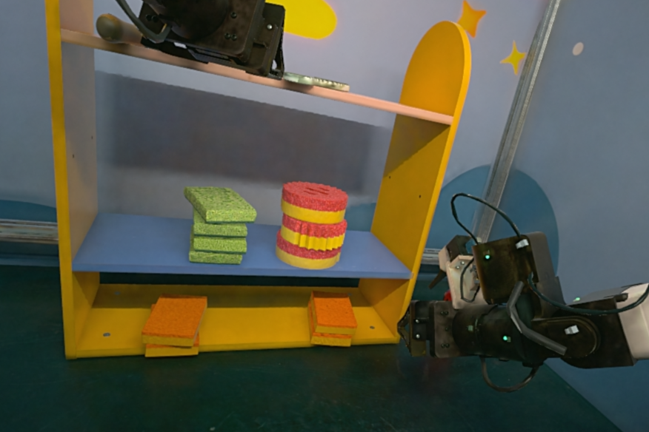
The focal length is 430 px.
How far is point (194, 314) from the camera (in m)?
0.652
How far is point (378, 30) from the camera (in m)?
0.841
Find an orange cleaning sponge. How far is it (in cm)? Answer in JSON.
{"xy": [170, 325], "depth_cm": 61.3}
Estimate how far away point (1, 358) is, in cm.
56.1
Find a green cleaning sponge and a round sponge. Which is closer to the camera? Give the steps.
Green cleaning sponge: at (216, 208), depth ≈ 58.2 cm
Round sponge: at (293, 233), depth ≈ 64.6 cm
Comparison: 58.2 < 64.6
Closer to the camera: green cleaning sponge
